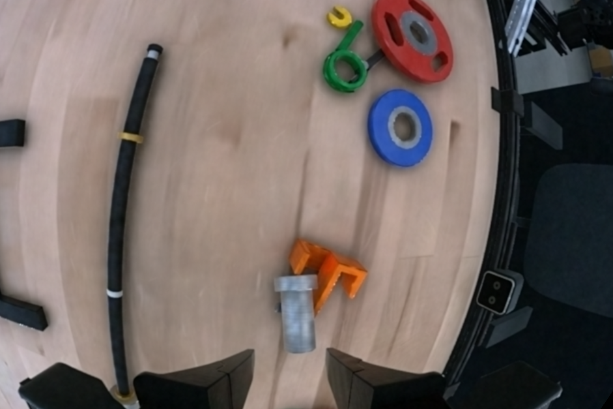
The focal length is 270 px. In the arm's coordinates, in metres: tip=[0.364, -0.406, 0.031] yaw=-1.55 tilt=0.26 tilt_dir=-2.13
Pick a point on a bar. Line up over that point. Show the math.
Bar: at (114, 256)
Going straight down, the gripper lands at: (272, 306)
Error right in the picture ≈ -0.111 m
Error up in the picture ≈ 0.048 m
Picture right, in the arm's axes = (cos(yaw), sin(yaw)) = (cos(-1.55), sin(-1.55)) = (0.021, -1.000)
Picture up, in the arm's axes = (-sin(yaw), cos(yaw)) = (1.000, 0.021)
Move = error right * picture right + error up * picture up = -0.111 * (0.021, -1.000) + 0.048 * (1.000, 0.021) = (0.046, 0.112) m
Goal = tip + move = (0.364, -0.406) + (0.046, 0.112) = (0.410, -0.294) m
Distance to move = sqrt(0.046^2 + 0.112^2) = 0.121 m
Already lined up (within 0.02 m)? 0.121 >= 0.02, so no
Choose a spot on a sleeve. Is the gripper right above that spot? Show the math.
Sleeve: at (301, 295)
Going straight down, the gripper lands at: (272, 306)
Error right in the picture ≈ 0.015 m
Error up in the picture ≈ 0.024 m
Picture right, in the arm's axes = (cos(yaw), sin(yaw)) = (cos(-1.55), sin(-1.55)) = (0.021, -1.000)
Picture up, in the arm's axes = (-sin(yaw), cos(yaw)) = (1.000, 0.021)
Move = error right * picture right + error up * picture up = 0.015 * (0.021, -1.000) + 0.024 * (1.000, 0.021) = (0.024, -0.014) m
Goal = tip + move = (0.364, -0.406) + (0.024, -0.014) = (0.388, -0.420) m
Distance to move = sqrt(0.024^2 + (-0.014)^2) = 0.028 m
Lined up (within 0.02 m)? 0.028 >= 0.02, so no
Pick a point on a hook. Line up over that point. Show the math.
Hook: at (305, 258)
Going straight down, the gripper lands at: (272, 306)
Error right in the picture ≈ 0.018 m
Error up in the picture ≈ 0.049 m
Picture right, in the arm's axes = (cos(yaw), sin(yaw)) = (cos(-1.55), sin(-1.55)) = (0.021, -1.000)
Picture up, in the arm's axes = (-sin(yaw), cos(yaw)) = (1.000, 0.021)
Move = error right * picture right + error up * picture up = 0.018 * (0.021, -1.000) + 0.049 * (1.000, 0.021) = (0.049, -0.017) m
Goal = tip + move = (0.364, -0.406) + (0.049, -0.017) = (0.413, -0.423) m
Distance to move = sqrt(0.049^2 + (-0.017)^2) = 0.052 m
Already lined up (within 0.02 m)? 0.052 >= 0.02, so no
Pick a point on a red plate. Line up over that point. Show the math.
Red plate: at (398, 14)
Going straight down, the gripper lands at: (272, 306)
Error right in the picture ≈ 0.106 m
Error up in the picture ≈ 0.241 m
Picture right, in the arm's axes = (cos(yaw), sin(yaw)) = (cos(-1.55), sin(-1.55)) = (0.021, -1.000)
Picture up, in the arm's axes = (-sin(yaw), cos(yaw)) = (1.000, 0.021)
Move = error right * picture right + error up * picture up = 0.106 * (0.021, -1.000) + 0.241 * (1.000, 0.021) = (0.243, -0.101) m
Goal = tip + move = (0.364, -0.406) + (0.243, -0.101) = (0.607, -0.507) m
Distance to move = sqrt(0.243^2 + (-0.101)^2) = 0.263 m
Already lined up (within 0.02 m)? 0.263 >= 0.02, so no
